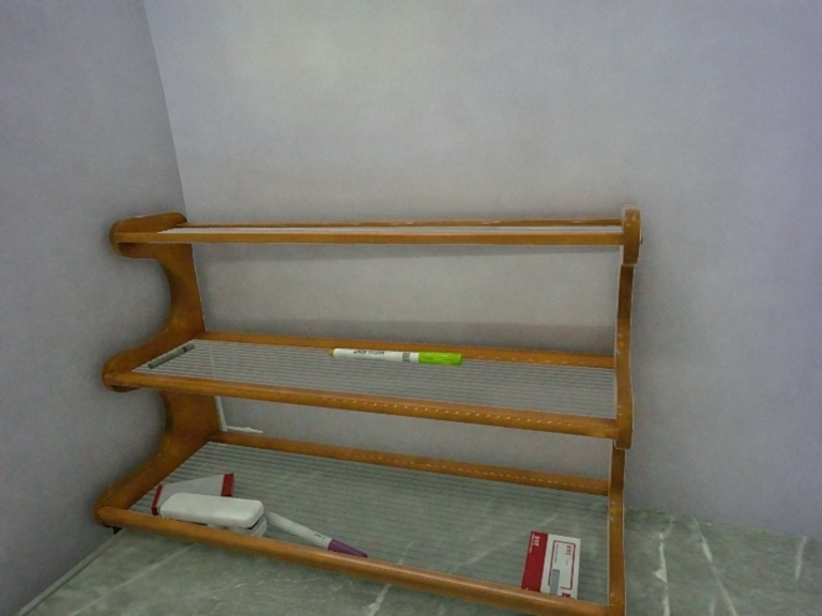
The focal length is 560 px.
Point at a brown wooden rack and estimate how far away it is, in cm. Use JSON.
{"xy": [470, 539], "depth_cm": 51.7}
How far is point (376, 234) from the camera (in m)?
0.472
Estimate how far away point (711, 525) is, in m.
0.542
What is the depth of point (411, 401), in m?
0.468
